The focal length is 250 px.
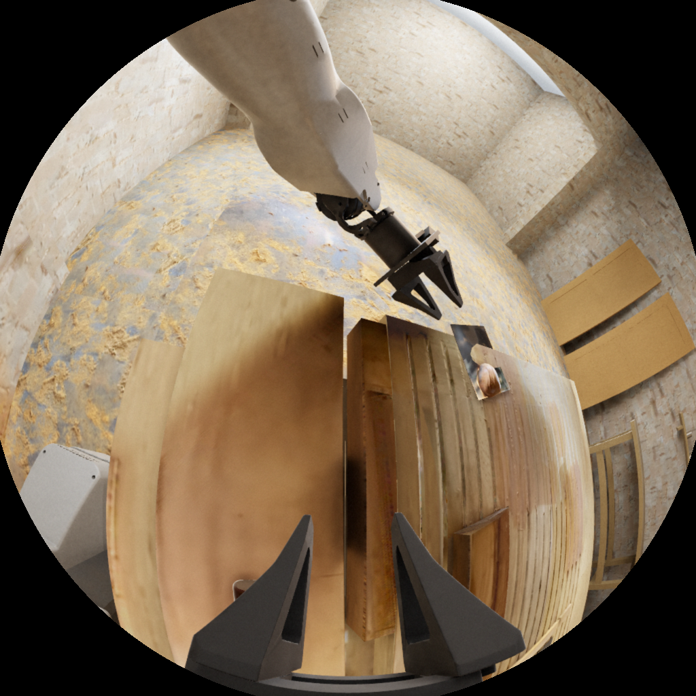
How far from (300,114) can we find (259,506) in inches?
12.00

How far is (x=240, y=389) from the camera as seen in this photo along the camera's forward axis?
7.19 inches

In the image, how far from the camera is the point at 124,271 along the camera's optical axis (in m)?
0.833

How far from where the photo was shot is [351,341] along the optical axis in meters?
0.275

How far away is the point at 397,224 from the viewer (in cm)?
28.6

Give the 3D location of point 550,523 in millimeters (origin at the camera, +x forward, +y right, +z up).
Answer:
(246, 347, -302)

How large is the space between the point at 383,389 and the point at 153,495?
23.6 centimetres

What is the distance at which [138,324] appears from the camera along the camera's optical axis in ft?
2.569

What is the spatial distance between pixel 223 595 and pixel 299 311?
26.1 centimetres

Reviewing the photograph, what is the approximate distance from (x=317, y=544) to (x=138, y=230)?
1.654 meters

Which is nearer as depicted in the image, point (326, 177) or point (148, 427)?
point (148, 427)

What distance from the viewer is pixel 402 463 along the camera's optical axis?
0.681ft

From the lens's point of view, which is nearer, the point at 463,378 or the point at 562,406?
the point at 463,378

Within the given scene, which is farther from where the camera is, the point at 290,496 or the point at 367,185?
the point at 367,185

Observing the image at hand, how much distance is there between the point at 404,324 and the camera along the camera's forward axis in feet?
0.952

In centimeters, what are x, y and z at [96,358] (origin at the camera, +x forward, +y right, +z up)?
(63.7, -102.1, -4.3)

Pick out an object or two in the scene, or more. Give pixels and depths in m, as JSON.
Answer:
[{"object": "long wooden offcut", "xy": [370, 578], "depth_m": 0.140}]

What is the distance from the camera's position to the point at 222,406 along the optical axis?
171mm
